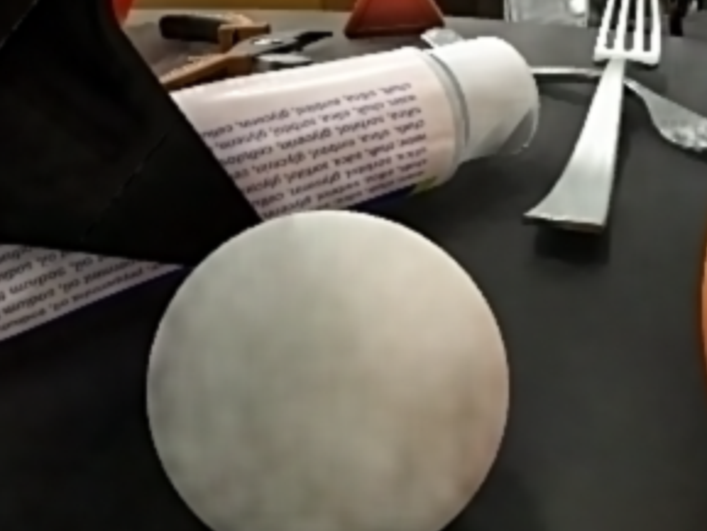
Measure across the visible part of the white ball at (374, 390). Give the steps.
True size ≈ 3.6 cm
Edges: (146, 390), (508, 390)
Size in the image = 508 - 146 = 362 px
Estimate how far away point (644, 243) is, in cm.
13.8
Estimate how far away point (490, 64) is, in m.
0.164
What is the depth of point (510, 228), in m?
0.153
